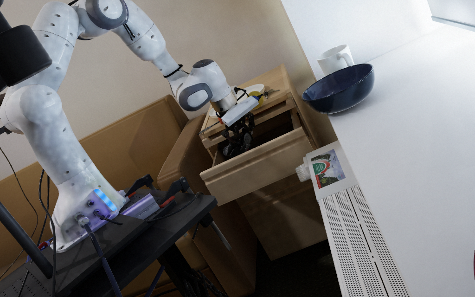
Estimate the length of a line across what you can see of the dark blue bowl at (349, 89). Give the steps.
Physical size: about 17.0 cm
Edges: (307, 105), (374, 75)
Size in pixels = sqrt((374 - 307)^2 + (105 - 75)^2) = 73 px
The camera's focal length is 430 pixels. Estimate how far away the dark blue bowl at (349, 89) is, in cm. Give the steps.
Distance from the camera = focal length * physical size / size in pixels = 430 * 17.0 / 73 = 100.1 cm
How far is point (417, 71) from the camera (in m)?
1.046
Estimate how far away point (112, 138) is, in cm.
218.5
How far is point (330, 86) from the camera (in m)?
1.148
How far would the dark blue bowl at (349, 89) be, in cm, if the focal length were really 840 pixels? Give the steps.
Distance from the camera = focal length * physical size / size in pixels = 840 * 17.0 / 73 = 195.6 cm
